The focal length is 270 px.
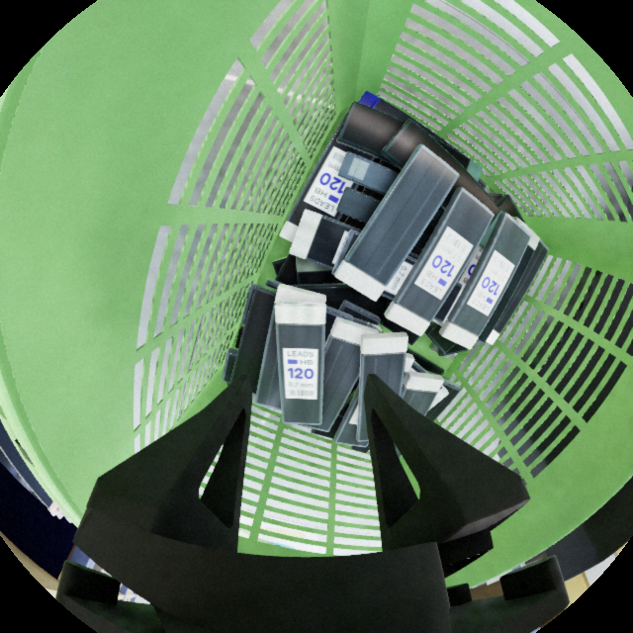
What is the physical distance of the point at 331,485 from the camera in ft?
0.713

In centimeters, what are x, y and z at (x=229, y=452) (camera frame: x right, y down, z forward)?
(-3.3, 5.2, 8.8)

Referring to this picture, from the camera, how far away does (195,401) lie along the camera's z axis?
0.669ft

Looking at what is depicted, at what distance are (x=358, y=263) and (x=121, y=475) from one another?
15.2 centimetres

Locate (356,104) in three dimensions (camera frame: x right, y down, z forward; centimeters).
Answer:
(2.6, -13.6, 13.1)

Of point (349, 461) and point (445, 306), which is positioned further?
point (349, 461)

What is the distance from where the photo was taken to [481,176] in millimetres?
179

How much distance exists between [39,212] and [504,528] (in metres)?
0.274

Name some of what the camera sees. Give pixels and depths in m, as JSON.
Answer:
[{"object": "green basket", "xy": [152, 85], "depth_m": 0.032}, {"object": "grey lead tube", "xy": [402, 218], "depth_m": 0.146}, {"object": "dark grey refill case", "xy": [363, 135], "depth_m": 0.140}]

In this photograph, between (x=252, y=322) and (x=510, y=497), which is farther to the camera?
(x=252, y=322)

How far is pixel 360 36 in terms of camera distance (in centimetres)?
8.4

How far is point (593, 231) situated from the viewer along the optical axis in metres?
0.118

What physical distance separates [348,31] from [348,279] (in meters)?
0.149

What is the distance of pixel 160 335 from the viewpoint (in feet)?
0.321

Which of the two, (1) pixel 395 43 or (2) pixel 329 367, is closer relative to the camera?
(1) pixel 395 43

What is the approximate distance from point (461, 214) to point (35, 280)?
193 mm

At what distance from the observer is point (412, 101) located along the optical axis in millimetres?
164

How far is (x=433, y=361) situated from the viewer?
256 millimetres
